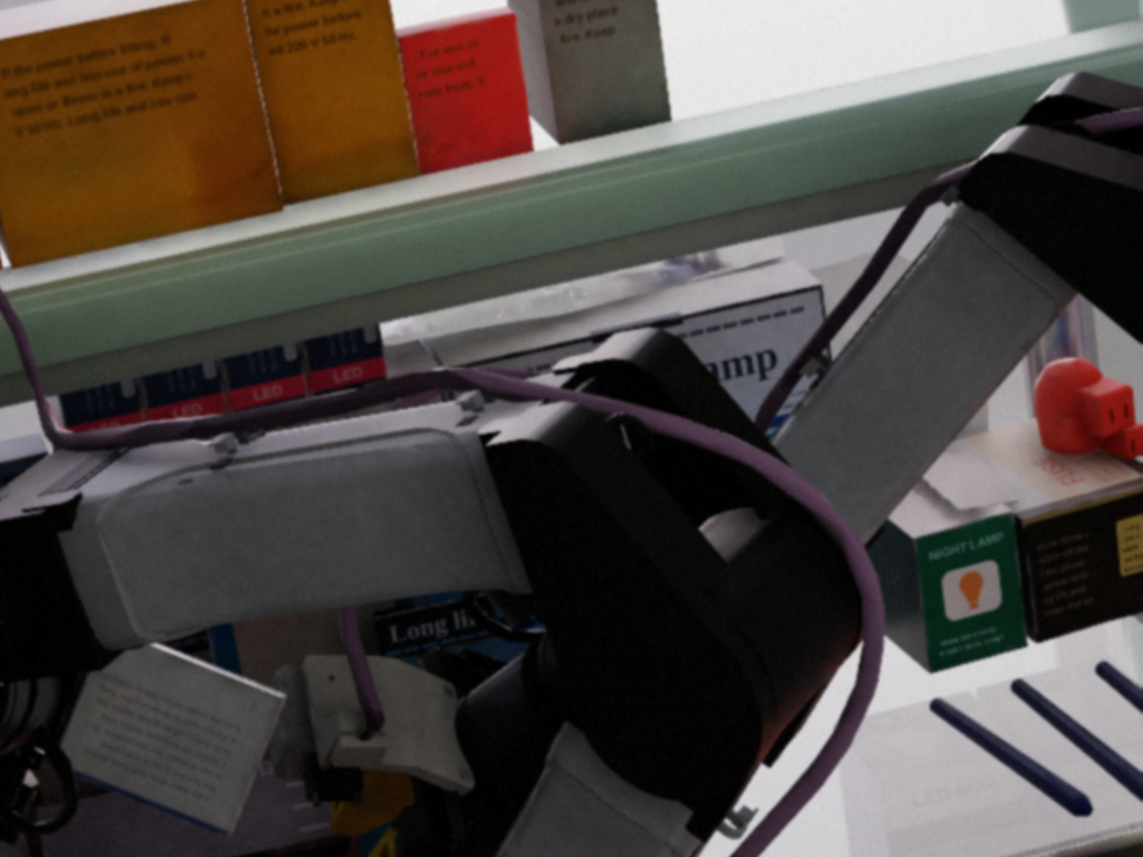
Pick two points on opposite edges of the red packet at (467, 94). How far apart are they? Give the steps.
Physical size ≈ 5.9 cm
Endpoints: (454, 17), (479, 162)
Apparent size = √((479 - 454)² + (162 - 17)²) = 147 px
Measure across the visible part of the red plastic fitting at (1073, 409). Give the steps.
Physical size ≈ 4.9 cm
Endpoints: (1035, 409), (1134, 409)
Apparent size = 1134 - 1035 = 99 px
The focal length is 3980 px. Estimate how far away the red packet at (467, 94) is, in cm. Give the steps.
Distance = focal length × physical size / apparent size = 3980 × 5.9 / 147 = 159.7 cm
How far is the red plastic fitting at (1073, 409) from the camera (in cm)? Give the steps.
Distance = focal length × physical size / apparent size = 3980 × 4.9 / 99 = 197.0 cm
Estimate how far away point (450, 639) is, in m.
1.803
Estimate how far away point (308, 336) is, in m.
1.542
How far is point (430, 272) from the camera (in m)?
1.545
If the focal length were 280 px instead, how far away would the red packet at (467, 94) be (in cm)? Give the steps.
Distance = focal length × physical size / apparent size = 280 × 5.9 / 147 = 11.2 cm
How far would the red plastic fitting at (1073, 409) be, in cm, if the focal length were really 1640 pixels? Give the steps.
Distance = focal length × physical size / apparent size = 1640 × 4.9 / 99 = 81.2 cm
